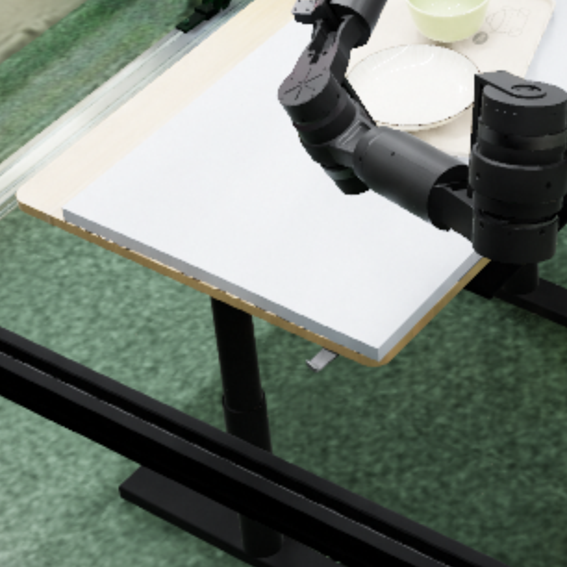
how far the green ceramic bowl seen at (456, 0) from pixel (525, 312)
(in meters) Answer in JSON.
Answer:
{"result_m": 0.64}
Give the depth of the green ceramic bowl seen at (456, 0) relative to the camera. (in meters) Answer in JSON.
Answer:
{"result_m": 3.35}
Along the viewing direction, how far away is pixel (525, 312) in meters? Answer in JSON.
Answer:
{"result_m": 3.79}
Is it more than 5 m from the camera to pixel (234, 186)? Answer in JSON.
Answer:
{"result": false}
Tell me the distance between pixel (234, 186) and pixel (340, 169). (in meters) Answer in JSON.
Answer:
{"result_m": 0.49}
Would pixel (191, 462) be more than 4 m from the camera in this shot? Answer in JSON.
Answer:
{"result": false}
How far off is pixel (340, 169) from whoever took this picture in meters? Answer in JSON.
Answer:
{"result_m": 2.63}
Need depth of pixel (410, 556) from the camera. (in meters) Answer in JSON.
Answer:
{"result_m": 1.84}
